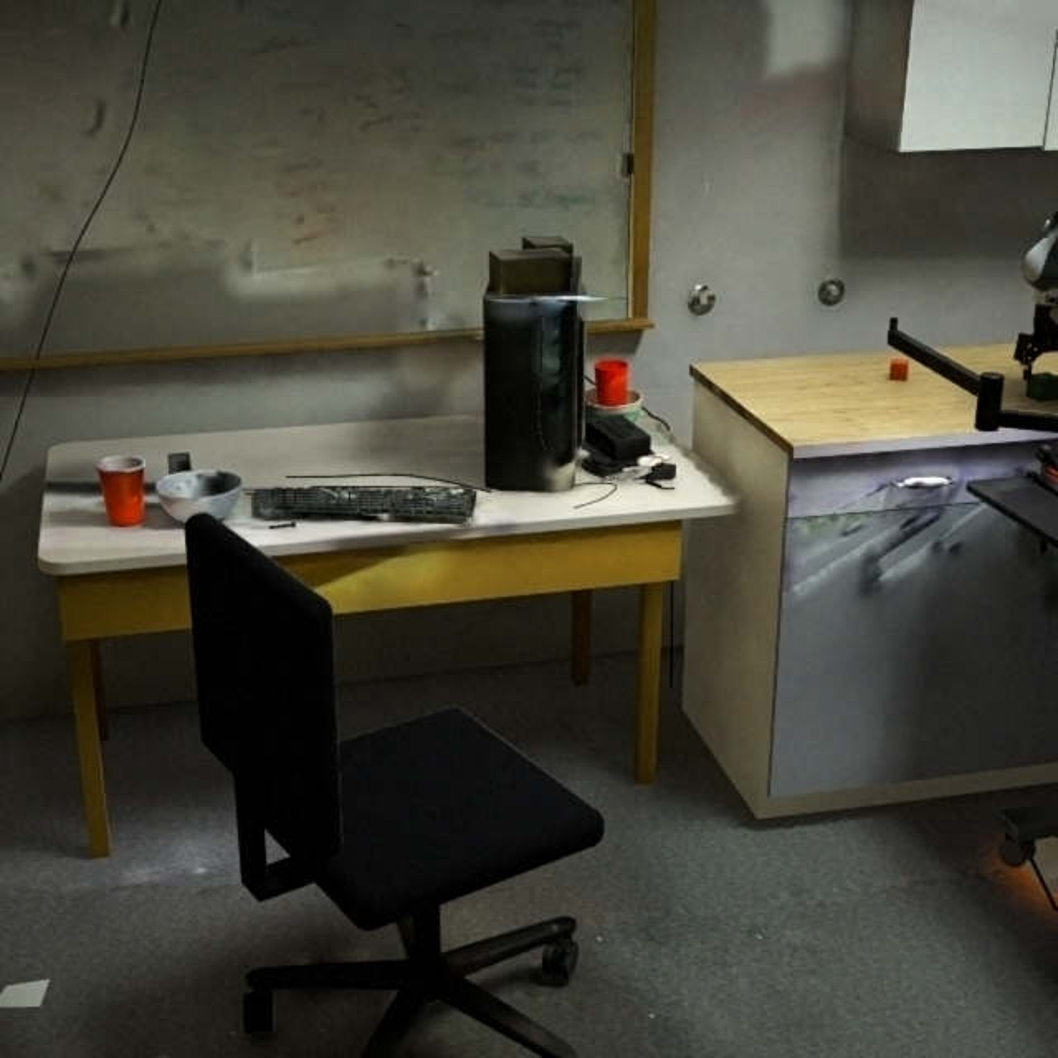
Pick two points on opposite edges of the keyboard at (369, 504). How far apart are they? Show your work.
Physical size: about 45.2 cm
Opposite edges: (256, 502), (474, 507)
Apparent size = sqrt((474 - 256)^2 + (507 - 502)^2) = 218 px
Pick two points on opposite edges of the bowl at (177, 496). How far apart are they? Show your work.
Physical size: about 16.2 cm
Opposite edges: (158, 498), (241, 491)
Apparent size = sqrt((241 - 158)^2 + (498 - 491)^2) = 83 px
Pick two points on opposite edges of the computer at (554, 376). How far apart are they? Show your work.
Physical size: about 42.8 cm
Opposite edges: (554, 290), (554, 492)
Apparent size = 492 - 290 = 202 px
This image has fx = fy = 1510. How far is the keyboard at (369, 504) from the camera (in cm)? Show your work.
Distance from the camera = focal length * physical size / apparent size = 1510 * 45.2 / 218 = 313.1 cm
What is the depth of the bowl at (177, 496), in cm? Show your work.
Distance from the camera = focal length * physical size / apparent size = 1510 * 16.2 / 83 = 294.7 cm
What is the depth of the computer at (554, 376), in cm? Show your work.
Distance from the camera = focal length * physical size / apparent size = 1510 * 42.8 / 202 = 319.9 cm
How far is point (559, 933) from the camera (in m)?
2.834
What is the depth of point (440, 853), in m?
2.372
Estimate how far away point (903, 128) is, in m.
3.520
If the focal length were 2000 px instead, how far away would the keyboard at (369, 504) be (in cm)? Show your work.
Distance from the camera = focal length * physical size / apparent size = 2000 * 45.2 / 218 = 414.7 cm
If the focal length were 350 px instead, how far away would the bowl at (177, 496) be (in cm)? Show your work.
Distance from the camera = focal length * physical size / apparent size = 350 * 16.2 / 83 = 68.3 cm
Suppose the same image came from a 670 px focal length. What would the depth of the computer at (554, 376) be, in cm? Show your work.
Distance from the camera = focal length * physical size / apparent size = 670 * 42.8 / 202 = 142.0 cm
